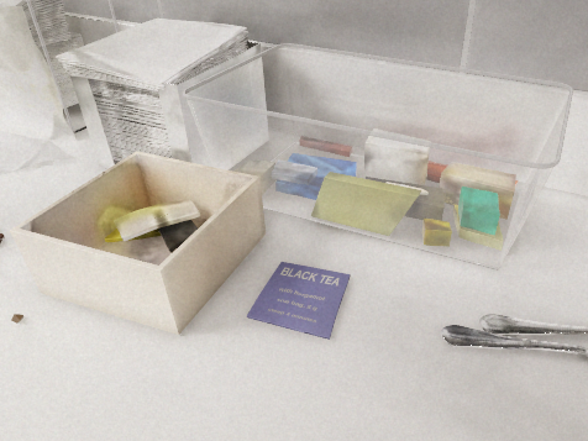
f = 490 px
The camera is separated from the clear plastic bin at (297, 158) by 43 centimeters.
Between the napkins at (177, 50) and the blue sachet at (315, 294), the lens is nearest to the blue sachet.
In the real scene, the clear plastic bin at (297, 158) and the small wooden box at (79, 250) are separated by 19 centimeters, point to point.
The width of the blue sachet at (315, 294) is 7 centimeters.
